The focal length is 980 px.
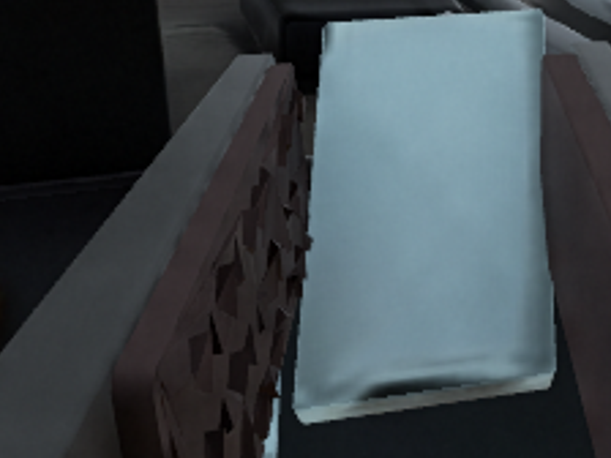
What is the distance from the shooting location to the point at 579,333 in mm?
72

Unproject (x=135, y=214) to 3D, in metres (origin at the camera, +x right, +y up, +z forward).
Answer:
(-0.010, 0.001, 0.062)

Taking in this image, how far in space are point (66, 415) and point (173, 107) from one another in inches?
7.88

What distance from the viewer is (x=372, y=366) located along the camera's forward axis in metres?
0.09

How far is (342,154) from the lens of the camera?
0.328 ft

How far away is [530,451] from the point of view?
140mm

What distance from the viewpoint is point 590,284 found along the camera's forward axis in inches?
2.58

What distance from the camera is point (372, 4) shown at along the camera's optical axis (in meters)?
0.23

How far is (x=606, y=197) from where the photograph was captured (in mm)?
60

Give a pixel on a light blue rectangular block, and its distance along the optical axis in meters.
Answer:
[424, 263], 0.094 meters

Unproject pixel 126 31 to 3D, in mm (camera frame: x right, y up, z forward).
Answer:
(-32, 36, 183)

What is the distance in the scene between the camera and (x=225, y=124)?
0.08 metres
